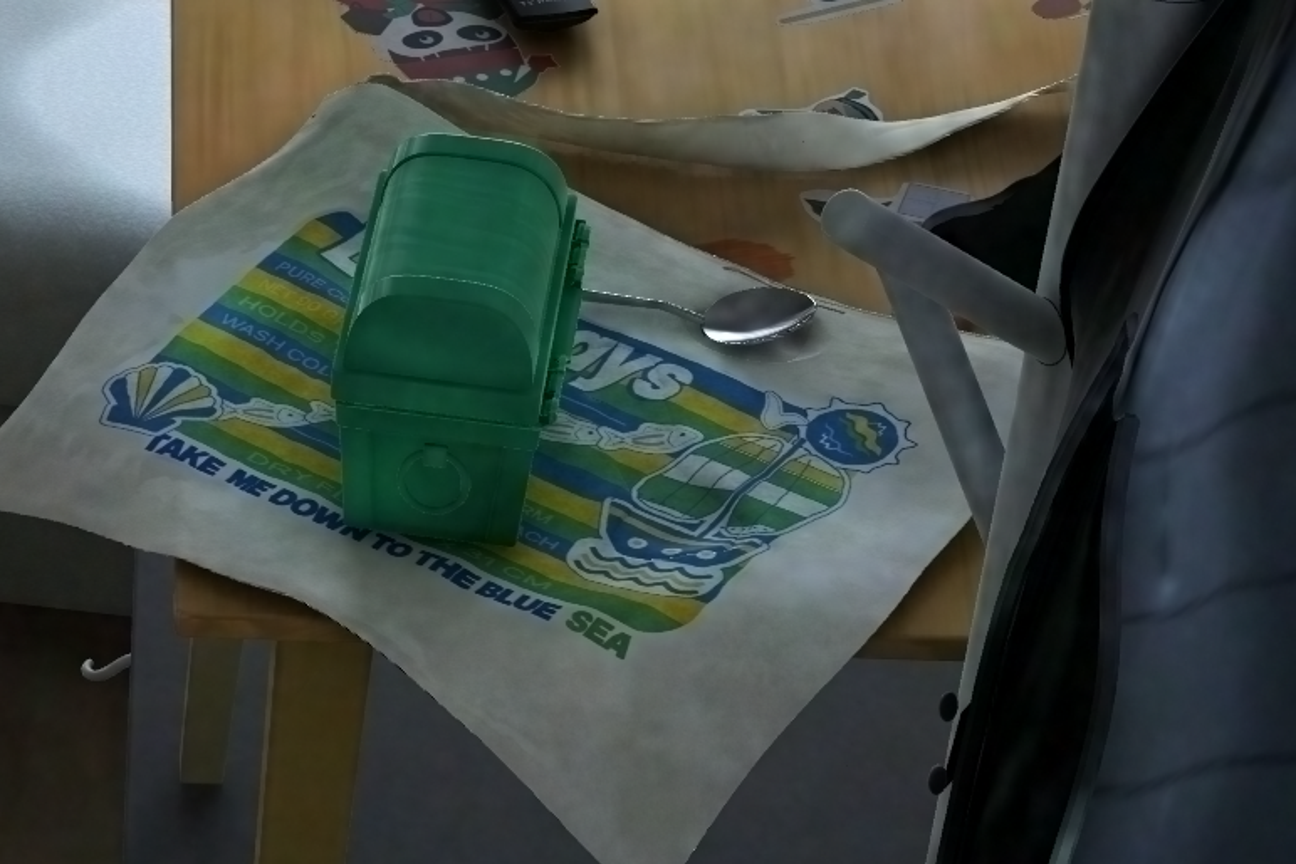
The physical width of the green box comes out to 0.08 m.
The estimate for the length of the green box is 0.16 m.
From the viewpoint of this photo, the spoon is 2.20 m away.
